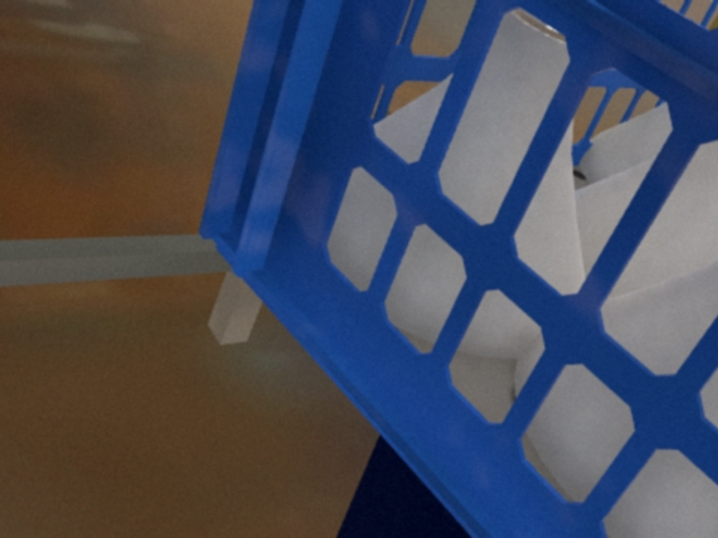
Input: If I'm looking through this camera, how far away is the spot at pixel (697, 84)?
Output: Estimated at 6.2 inches.
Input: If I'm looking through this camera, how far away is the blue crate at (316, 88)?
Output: Estimated at 9.7 inches.
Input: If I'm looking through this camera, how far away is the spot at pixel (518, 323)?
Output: Estimated at 10.7 inches.
